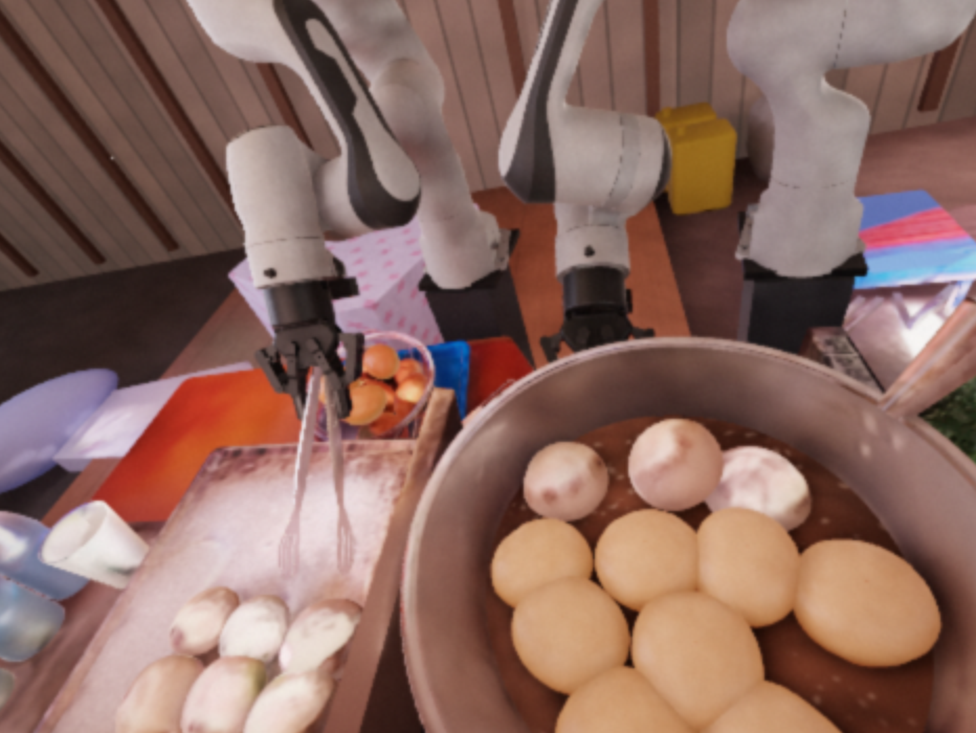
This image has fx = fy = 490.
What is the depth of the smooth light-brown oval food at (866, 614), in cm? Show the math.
True size ≈ 7.1 cm
Opposite edges: (858, 665), (877, 546)
Size in the image = √((877 − 858)² + (665 − 546)²) = 121 px
Depth = focal length × true size ÷ size in the image = 490 × 7.1 ÷ 121 = 28.8 cm
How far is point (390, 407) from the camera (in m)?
0.843
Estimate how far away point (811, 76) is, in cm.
61.6
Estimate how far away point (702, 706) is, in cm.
27.8
